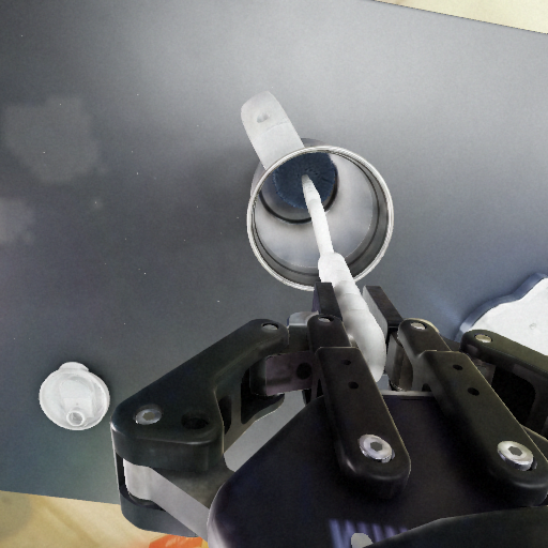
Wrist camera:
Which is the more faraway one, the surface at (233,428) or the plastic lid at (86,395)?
plastic lid at (86,395)

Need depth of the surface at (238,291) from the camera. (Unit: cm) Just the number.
48.2

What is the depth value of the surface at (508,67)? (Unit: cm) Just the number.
40.5

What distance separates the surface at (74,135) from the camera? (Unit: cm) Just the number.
42.5

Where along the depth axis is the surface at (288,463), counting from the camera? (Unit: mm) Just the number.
75

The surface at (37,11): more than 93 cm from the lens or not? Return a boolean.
False

